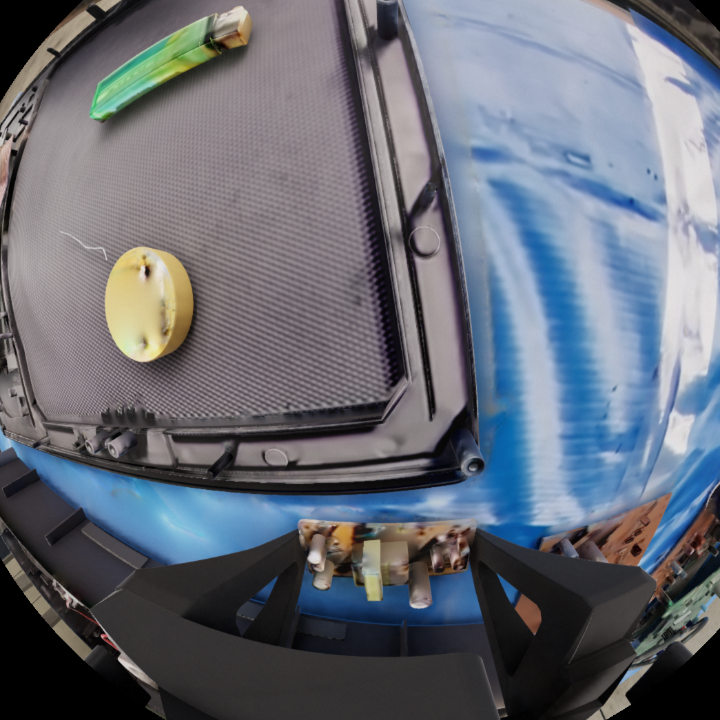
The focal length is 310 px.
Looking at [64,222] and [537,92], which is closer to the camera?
[537,92]

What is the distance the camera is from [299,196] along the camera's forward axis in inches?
3.33

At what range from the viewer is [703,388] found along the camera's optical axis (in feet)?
0.280

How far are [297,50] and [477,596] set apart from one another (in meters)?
0.214

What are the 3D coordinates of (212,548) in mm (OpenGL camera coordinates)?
(-79, -100, -130)

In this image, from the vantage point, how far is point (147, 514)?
0.433ft

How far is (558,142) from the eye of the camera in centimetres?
7.3

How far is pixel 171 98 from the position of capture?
0.258ft

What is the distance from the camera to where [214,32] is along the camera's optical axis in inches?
2.31

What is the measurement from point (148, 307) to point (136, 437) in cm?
6.2

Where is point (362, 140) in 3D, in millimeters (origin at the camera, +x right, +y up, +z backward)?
(-1, 68, -78)

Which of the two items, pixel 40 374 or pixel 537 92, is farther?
pixel 40 374

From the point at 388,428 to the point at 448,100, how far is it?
11.3cm

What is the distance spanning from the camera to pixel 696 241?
7.1 centimetres

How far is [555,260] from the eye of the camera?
0.276 feet

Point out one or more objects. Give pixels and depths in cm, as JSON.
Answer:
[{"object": "yellow disc", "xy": [146, 304], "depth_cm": 8.4}, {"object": "green lighter", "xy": [236, 27], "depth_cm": 5.8}, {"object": "small brown circuit board", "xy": [446, 545], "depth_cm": 10.2}]

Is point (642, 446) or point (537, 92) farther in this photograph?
point (642, 446)

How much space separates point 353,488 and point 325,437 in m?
0.022
